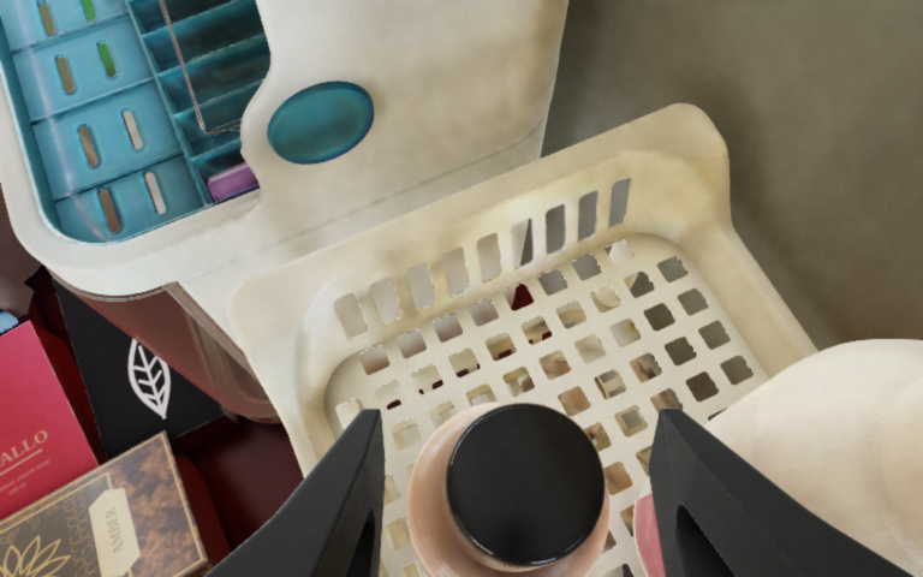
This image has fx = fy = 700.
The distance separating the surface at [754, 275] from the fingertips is 153 millimetres.
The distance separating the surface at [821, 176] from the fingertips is 156 millimetres.
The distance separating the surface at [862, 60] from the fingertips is 147 millimetres.
